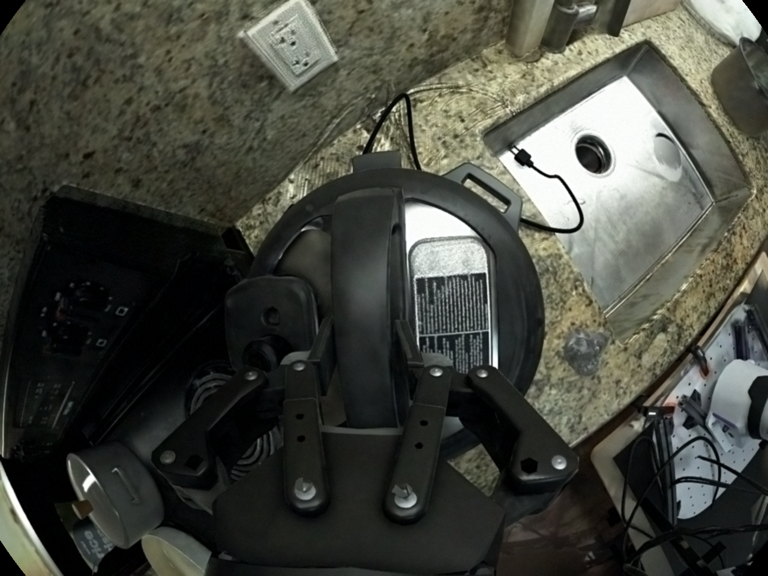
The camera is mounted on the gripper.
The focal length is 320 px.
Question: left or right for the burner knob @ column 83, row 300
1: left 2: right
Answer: 1

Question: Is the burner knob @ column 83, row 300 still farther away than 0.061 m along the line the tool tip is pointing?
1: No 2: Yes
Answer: 1

